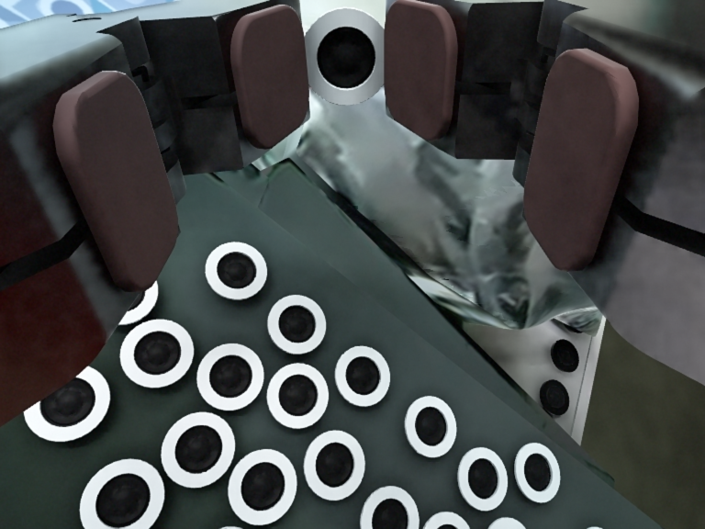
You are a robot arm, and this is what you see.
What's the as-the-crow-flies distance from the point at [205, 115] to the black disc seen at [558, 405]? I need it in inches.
12.4 in.
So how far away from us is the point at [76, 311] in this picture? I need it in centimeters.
5.9 cm.
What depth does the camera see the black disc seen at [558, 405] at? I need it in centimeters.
32.4 cm.
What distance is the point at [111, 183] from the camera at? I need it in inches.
2.4 in.
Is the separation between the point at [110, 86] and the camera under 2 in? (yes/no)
No.
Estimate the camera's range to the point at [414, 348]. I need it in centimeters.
23.0 cm.
